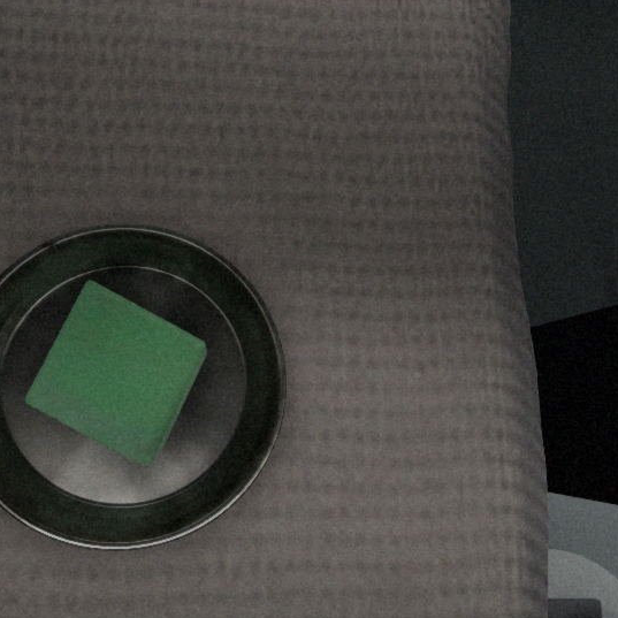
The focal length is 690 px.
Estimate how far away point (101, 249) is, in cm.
31.7
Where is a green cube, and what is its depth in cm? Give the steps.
Position in the image: (105, 388)
Endpoints: (55, 339), (181, 408)
Size in pixels = √((181 - 55)² + (408 - 339)²) = 144 px
Physical size ≈ 5.5 cm
Depth = focal length · physical size / size in pixels = 690 · 5.5 / 144 = 26.4 cm
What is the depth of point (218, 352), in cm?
32.0
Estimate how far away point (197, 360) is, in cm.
26.8
